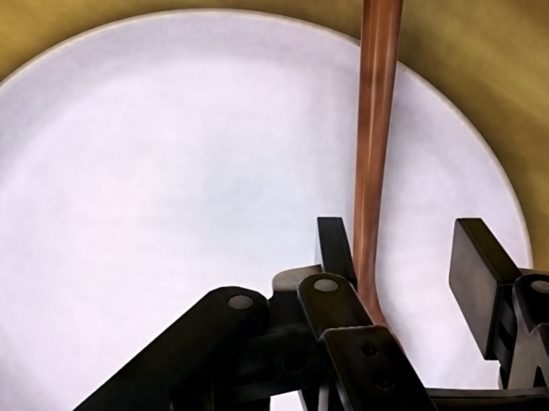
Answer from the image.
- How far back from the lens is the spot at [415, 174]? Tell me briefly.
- Roughly 0.238 metres from the viewpoint.
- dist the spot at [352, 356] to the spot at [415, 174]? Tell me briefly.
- Somewhere around 0.152 metres.
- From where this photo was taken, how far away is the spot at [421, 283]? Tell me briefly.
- Looks like 0.257 metres.
